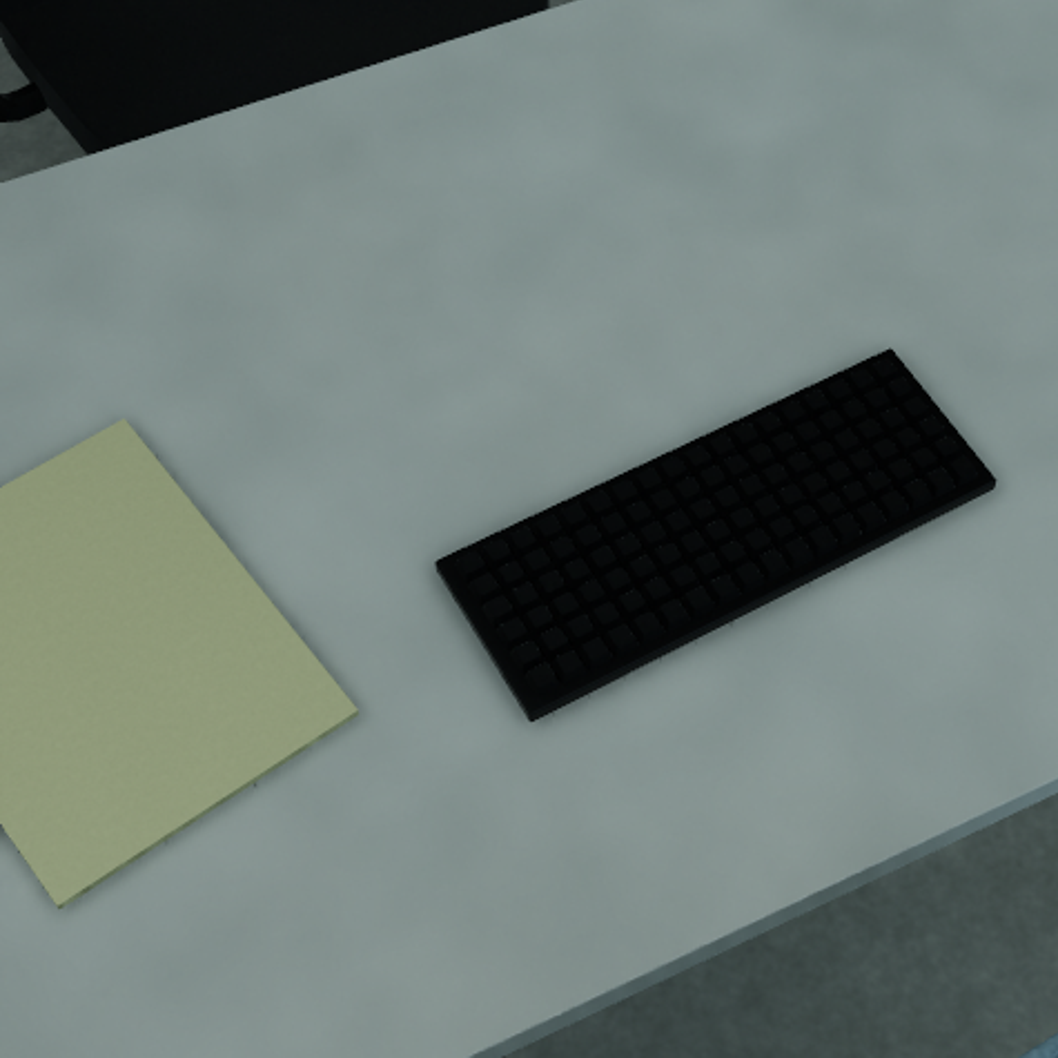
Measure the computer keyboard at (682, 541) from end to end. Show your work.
Real size ~ 35.4 cm
Edges: (481, 642), (942, 412)
Size in pixels = sqrt((942 - 481)**2 + (642 - 412)**2) = 515 px
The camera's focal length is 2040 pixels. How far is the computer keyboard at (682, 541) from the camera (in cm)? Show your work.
Distance from the camera = focal length * real size / size in pixels = 2040 * 35.4 / 515 = 140.2 cm
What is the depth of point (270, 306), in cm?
144.6
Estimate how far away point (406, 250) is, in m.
1.480
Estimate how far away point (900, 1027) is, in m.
1.929
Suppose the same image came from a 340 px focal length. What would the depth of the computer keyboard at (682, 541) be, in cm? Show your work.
Distance from the camera = focal length * real size / size in pixels = 340 * 35.4 / 515 = 23.4 cm
